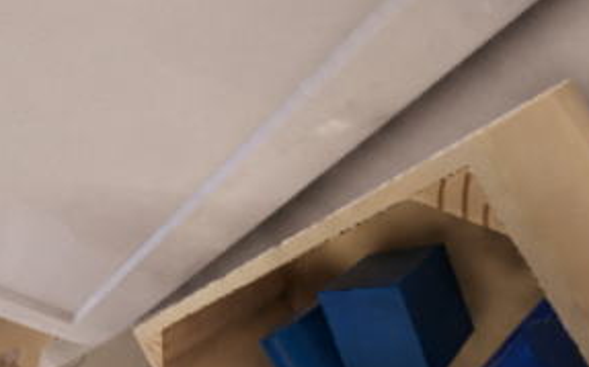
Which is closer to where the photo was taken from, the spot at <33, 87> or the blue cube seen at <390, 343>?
blue cube seen at <390, 343>

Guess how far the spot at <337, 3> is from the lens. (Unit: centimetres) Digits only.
12.8

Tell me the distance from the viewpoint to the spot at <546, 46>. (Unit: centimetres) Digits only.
12.6

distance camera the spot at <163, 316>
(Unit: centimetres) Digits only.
15.5

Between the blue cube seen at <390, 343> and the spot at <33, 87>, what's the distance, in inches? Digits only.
5.1

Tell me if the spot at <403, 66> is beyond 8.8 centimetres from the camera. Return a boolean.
True

